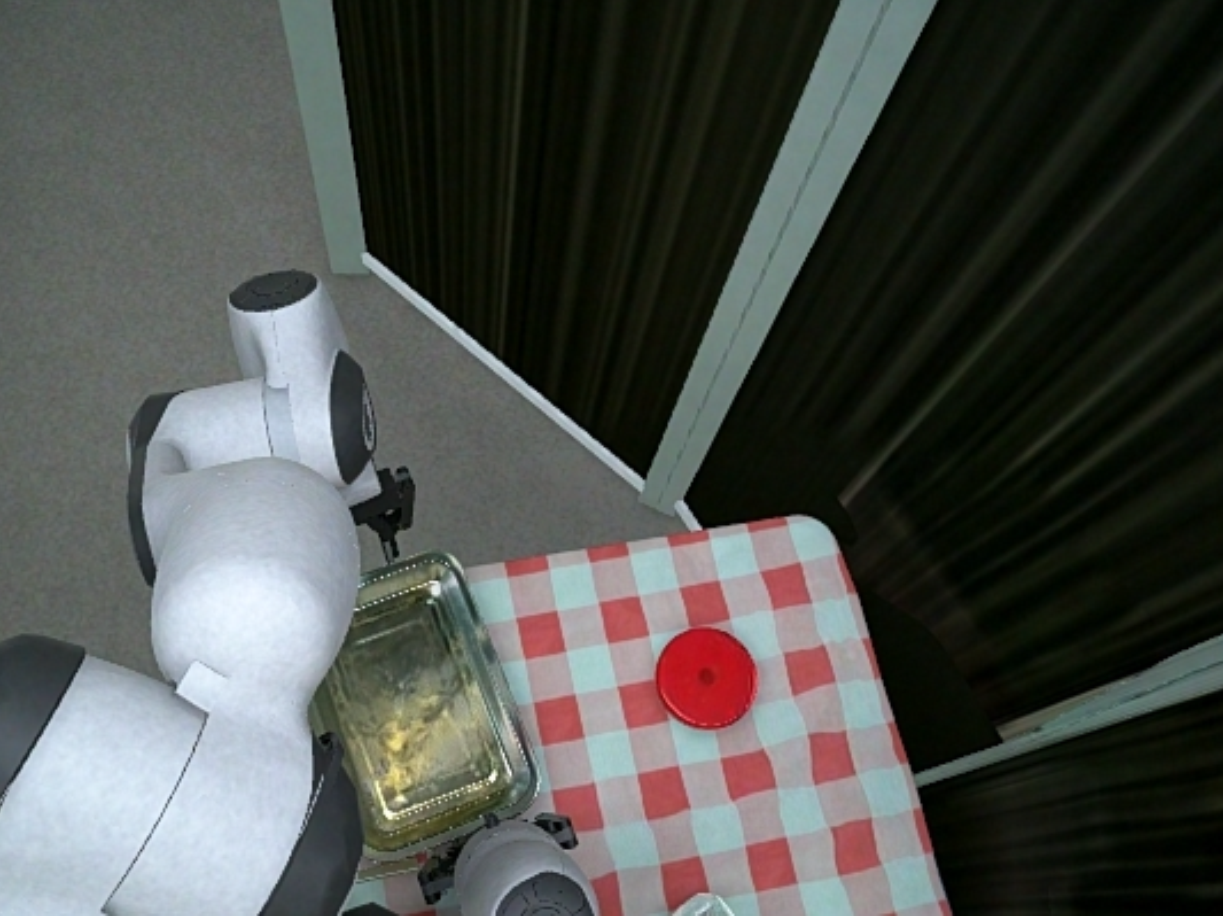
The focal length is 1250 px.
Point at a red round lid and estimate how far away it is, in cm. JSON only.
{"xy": [705, 680], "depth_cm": 118.5}
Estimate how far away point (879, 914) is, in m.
1.131
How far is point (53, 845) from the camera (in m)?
0.553
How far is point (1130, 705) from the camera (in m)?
1.113
